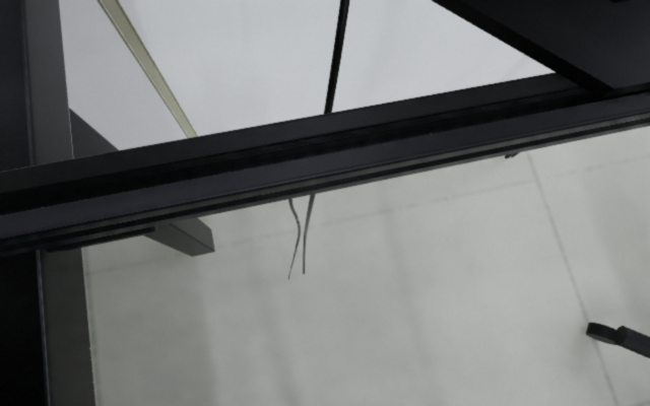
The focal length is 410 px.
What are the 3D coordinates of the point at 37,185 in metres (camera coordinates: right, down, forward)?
(-0.080, -0.005, 0.113)

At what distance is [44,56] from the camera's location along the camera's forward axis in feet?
0.513

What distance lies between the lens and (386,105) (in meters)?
0.127

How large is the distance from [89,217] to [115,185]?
1.3 cm

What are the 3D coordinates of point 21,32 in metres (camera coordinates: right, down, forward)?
(-0.109, -0.061, 0.146)

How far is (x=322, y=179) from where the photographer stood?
0.401 feet

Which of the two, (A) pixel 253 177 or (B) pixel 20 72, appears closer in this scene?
(A) pixel 253 177

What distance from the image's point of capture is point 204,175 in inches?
4.87

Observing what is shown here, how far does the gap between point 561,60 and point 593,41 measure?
13 millimetres

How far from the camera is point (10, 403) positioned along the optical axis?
11.8 centimetres

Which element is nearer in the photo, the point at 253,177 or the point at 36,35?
the point at 253,177

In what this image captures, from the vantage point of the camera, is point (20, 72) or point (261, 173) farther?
point (20, 72)

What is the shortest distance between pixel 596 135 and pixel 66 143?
20.1cm

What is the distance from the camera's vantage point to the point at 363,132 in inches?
5.11

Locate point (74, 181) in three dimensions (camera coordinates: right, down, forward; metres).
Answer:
(-0.071, -0.006, 0.115)

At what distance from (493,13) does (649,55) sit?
0.171 ft

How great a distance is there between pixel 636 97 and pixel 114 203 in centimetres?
16.6

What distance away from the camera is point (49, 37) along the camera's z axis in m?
0.164

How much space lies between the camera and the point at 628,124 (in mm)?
146

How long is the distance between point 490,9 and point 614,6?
4.3 centimetres

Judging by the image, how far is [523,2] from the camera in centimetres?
13.2
